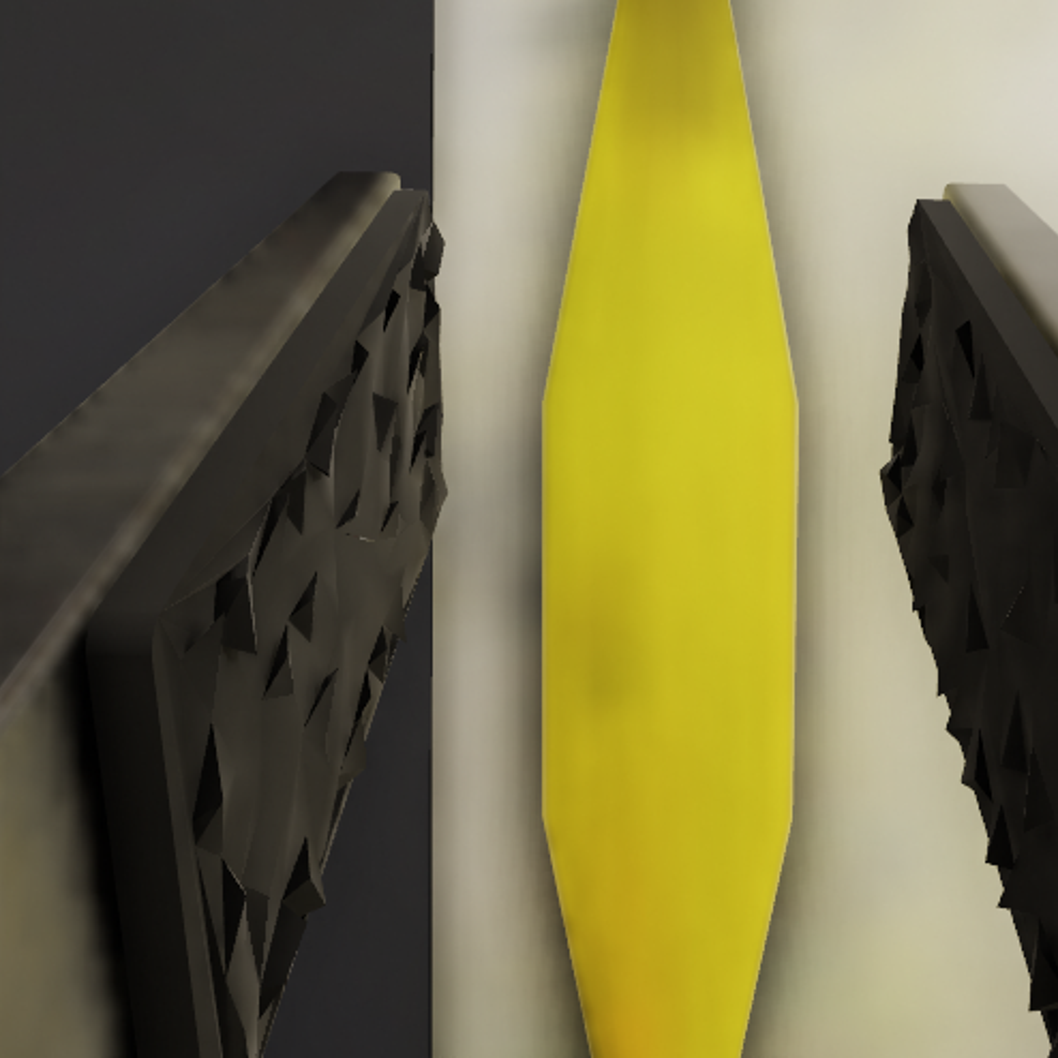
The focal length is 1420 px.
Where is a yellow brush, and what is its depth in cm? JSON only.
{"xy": [660, 630], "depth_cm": 11.5}
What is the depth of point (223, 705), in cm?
4.8
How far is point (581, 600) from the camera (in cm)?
11.7
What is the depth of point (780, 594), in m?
0.119
